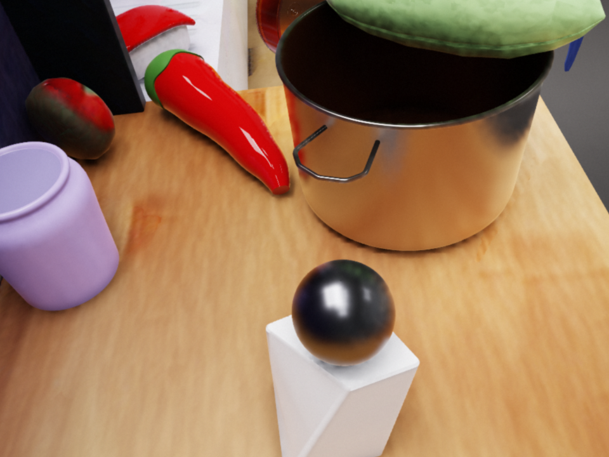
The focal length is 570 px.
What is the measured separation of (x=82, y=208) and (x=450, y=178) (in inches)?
5.11

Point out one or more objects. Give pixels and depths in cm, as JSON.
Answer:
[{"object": "purple cup", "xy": [25, 199], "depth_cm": 19.5}, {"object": "red chili pepper", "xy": [207, 92], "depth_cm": 27.2}]

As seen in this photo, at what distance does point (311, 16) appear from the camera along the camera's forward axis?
234 millimetres

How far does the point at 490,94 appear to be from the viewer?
25.4cm

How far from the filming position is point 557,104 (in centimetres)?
146.3

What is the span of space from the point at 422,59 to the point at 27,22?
0.613ft

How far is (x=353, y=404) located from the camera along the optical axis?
151 mm

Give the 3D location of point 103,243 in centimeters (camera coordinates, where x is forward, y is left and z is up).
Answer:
(22.4, 7.8, -0.6)

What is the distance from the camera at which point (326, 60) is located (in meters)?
0.25

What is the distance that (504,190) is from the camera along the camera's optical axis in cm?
21.8

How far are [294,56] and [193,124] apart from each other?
7.2 centimetres

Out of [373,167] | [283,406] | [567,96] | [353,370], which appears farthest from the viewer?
[567,96]

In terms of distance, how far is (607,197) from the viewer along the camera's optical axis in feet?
4.05

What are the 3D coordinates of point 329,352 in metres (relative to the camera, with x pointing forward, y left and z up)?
(0.135, -0.006, -0.029)

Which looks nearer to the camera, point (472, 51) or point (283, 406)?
point (283, 406)

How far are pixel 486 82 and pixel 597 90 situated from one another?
4.726 feet

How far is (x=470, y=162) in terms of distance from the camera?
19.2cm

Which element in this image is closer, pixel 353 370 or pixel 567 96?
pixel 353 370
